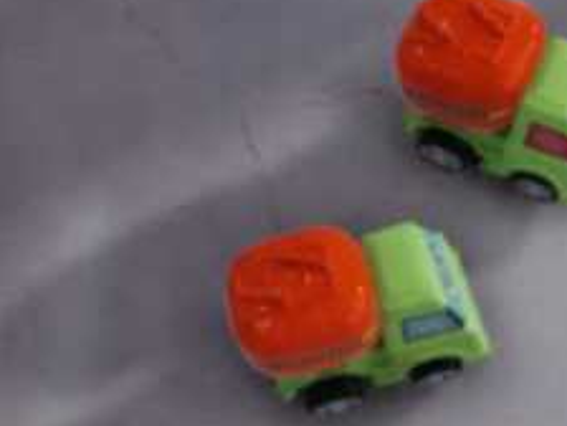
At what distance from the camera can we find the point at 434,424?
19.7 centimetres

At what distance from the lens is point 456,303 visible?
18.3 centimetres

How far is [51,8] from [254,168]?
88 mm

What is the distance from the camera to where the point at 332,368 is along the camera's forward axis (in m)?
0.187

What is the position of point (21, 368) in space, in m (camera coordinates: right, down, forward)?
(-0.066, 0.039, 0.222)

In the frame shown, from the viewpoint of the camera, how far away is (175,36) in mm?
256

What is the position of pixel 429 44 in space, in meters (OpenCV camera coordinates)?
(0.031, -0.035, 0.193)

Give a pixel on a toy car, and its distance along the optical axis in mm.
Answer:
(477, 90), 189 mm

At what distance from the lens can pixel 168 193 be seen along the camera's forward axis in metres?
0.235

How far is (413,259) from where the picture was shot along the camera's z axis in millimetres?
180

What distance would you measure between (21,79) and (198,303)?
0.303 ft

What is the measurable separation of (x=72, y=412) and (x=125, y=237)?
0.047m

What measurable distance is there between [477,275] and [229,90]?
0.084m

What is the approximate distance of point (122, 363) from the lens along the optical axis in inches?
8.55

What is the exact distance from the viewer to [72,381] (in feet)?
0.715
